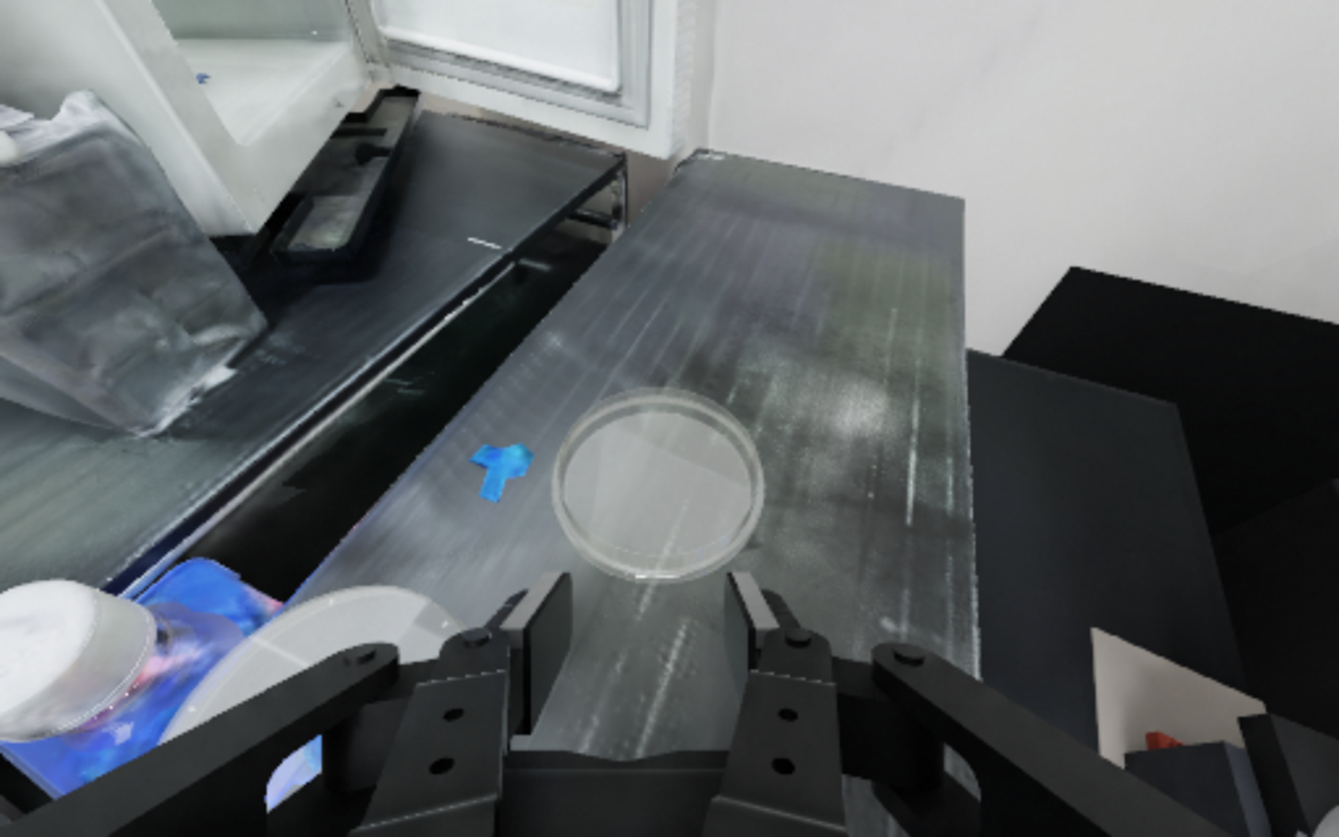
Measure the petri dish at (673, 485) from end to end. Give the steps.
Real span ≈ 9.1 cm
Edge pixels: (552, 485), (762, 485)
Apparent span = 762 − 552 = 210 px
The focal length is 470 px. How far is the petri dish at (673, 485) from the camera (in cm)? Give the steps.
Depth = focal length × real span ÷ apparent span = 470 × 9.1 ÷ 210 = 20.4 cm
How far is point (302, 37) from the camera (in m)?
0.42
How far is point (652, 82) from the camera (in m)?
0.34
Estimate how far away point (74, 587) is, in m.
0.14
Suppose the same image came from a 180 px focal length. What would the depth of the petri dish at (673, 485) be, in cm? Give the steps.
Depth = focal length × real span ÷ apparent span = 180 × 9.1 ÷ 210 = 7.8 cm
